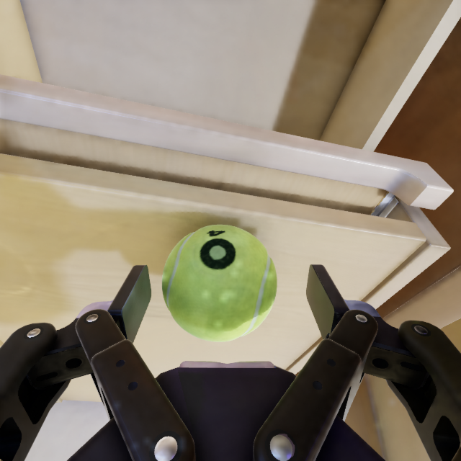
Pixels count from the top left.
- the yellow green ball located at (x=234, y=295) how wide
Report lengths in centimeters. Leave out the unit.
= 6.0
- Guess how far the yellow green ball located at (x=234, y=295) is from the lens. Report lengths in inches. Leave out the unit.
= 4.8
